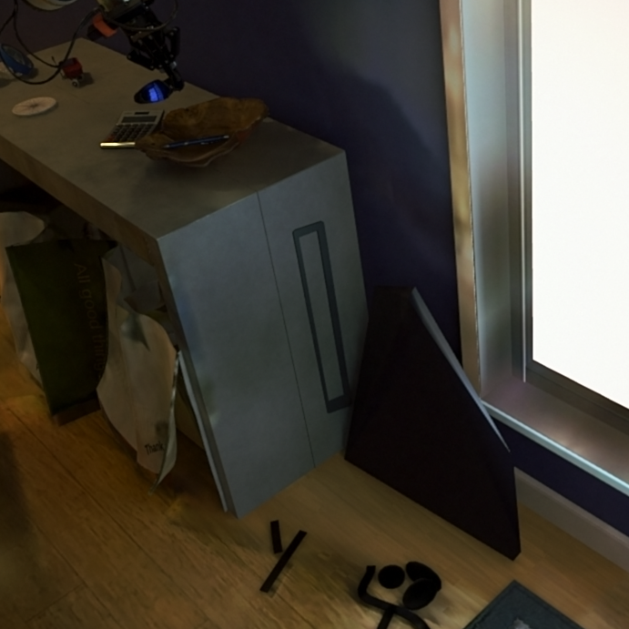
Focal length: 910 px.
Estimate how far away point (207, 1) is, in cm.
204.0
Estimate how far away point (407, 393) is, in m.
1.91
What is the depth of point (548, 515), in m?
1.99
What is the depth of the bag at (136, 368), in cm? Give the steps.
Real size ≈ 59.4 cm
Edges: (103, 254), (173, 491)
Size in the image = √((173 − 103)² + (491 − 254)²) = 247 px
Depth = focal length × real size / size in the image = 910 × 59.4 / 247 = 218.8 cm
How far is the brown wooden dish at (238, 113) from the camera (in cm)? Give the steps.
Real size ≈ 27.1 cm
Edges: (140, 151), (267, 117)
Size in the image = √((267 − 140)² + (151 − 117)²) = 131 px
Depth = focal length × real size / size in the image = 910 × 27.1 / 131 = 188.3 cm
